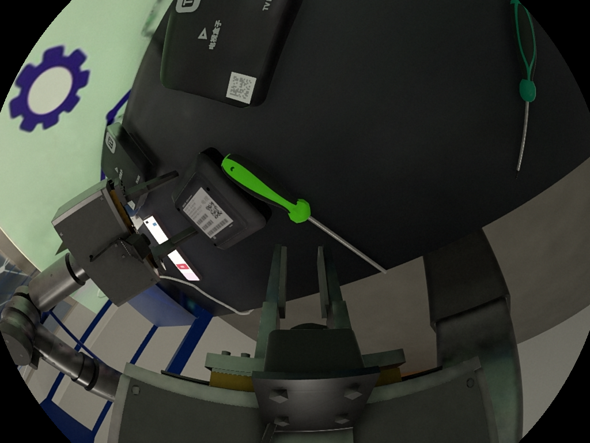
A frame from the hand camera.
Looking through the camera, the spot at (437, 326) is about 29.7 cm away.
The segment joining the screwdriver at (241, 168) and the black box at (213, 207) has a length of 6.2 cm.
Relative to the camera, the smartphone at (189, 271) is deeper than the screwdriver at (241, 168) by 21.3 cm.
In the depth comparison of the spot at (274, 67) and the black box at (213, 207), the closer one is the spot at (274, 67).
From where the picture was taken, the spot at (195, 173) is about 20.8 cm away.
Compared with the spot at (178, 391), the spot at (200, 82) is farther from the lens by 8.9 cm.
In this photo, of the spot at (110, 195) and the spot at (388, 362), the one closer to the camera is the spot at (388, 362).
The real-world distance between the spot at (178, 391) and the smartphone at (189, 271) is approximately 40.1 cm.
